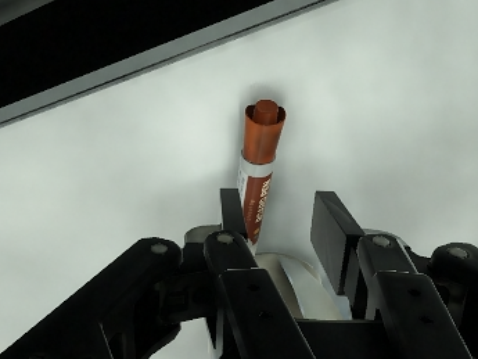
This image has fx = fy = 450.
Q1. On the wrist camera, does the arm need to shift up or down to be pointed dead at the marker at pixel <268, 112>? Reply in plain English.
A1. In my own camera frame, to point at the marker I have to go up.

Q2. What lateral and vertical jog brings the TCP onto the line toward the spot at pixel <324, 29>? Round it. Reply in plain English.
A2. Centering the claw on the spot at pixel <324, 29> means moving it 2 centimeters to the right and 7 centimeters up.

Q3. What left-right shift would put the TCP in line with the spot at pixel <462, 75>? Round it. Reply in plain English.
A3. I need to move sideways to line up with the spot at pixel <462, 75>, and the move is 9 centimeters to the right.

Q4. Operator question: is the spot at pixel <164, 209> on the right of the gripper? Write 1 for yes and 0 for no.
A4. 0

Q5. From the wrist camera's point of view, how high or low is the spot at pixel <462, 75> relative to the gripper's aim? Round it. Reply in plain English.
A5. The gripper's vertical error to the spot at pixel <462, 75>, expressed in its own frame, is 5 centimeters up.

Q6. How far to go forward till I'm level with the marker? Round it. Reply in plain English.
A6. Only counting the approach direction, the marker is forward of the fingertip plane by 4 centimeters.

